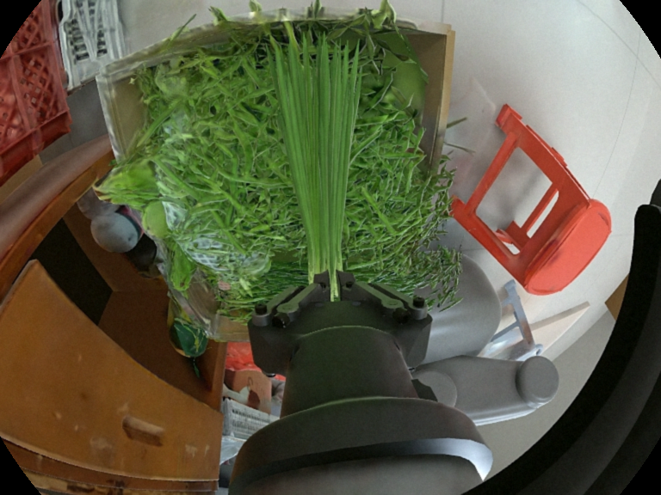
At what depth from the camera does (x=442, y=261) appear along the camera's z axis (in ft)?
1.255

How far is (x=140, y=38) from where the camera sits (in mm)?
274

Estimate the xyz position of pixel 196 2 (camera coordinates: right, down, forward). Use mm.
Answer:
(-224, -411, 259)

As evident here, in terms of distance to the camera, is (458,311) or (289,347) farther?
(458,311)

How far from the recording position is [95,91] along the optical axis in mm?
310

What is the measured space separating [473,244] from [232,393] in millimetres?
924

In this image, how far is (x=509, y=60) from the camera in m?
0.359

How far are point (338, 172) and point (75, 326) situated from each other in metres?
0.251

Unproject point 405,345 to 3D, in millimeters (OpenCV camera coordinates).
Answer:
(33, 43, 108)

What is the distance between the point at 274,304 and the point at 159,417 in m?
0.270

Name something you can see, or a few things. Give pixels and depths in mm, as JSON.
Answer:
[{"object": "wooden drawer", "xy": [51, 348], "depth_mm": 109}, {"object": "orange plastic stool", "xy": [560, 243], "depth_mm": 314}, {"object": "green chive stalk", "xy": [335, 191], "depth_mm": 170}]

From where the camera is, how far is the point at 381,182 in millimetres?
235

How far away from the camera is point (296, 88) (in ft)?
0.492

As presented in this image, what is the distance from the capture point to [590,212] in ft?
0.900

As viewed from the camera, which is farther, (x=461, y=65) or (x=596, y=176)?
(x=596, y=176)

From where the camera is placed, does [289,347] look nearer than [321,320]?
Yes

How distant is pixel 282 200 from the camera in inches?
8.55

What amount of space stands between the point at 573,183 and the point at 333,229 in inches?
16.60
